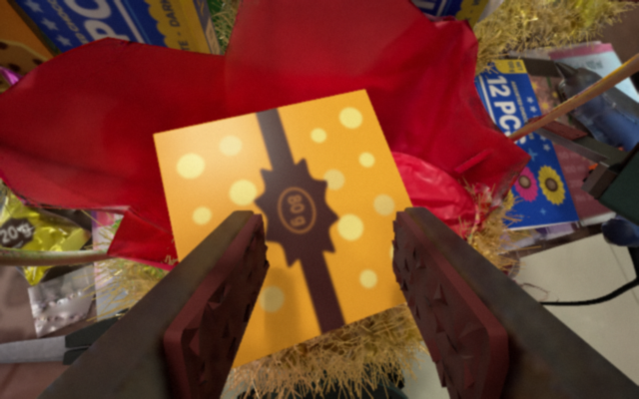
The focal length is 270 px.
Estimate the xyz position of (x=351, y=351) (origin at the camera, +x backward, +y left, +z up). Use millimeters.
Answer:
(-175, -21, -99)

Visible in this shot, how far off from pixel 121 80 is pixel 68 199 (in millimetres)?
61

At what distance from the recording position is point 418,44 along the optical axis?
0.196m

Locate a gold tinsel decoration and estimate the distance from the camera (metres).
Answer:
(546, 28), 0.295 metres

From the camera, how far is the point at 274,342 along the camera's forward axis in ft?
0.275

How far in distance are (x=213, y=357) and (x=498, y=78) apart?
1.176 feet

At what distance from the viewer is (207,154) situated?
3.81 inches

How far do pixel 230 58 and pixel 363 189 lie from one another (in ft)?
0.327

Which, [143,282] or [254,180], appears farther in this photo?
[143,282]

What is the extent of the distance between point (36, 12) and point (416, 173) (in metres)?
0.266

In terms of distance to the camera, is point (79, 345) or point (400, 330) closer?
point (400, 330)

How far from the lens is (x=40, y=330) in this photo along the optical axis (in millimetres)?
220

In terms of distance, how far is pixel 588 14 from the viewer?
0.303m

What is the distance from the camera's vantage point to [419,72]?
0.724ft

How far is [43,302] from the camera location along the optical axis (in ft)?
0.738

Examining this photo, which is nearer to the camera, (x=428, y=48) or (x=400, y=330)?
(x=400, y=330)

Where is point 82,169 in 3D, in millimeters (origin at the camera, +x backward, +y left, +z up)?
(-140, 124, 16)

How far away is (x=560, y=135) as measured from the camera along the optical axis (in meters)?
0.220

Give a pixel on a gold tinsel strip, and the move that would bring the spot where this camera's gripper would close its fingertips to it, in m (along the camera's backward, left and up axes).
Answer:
[368,335], offset (-0.108, -0.030, -0.079)
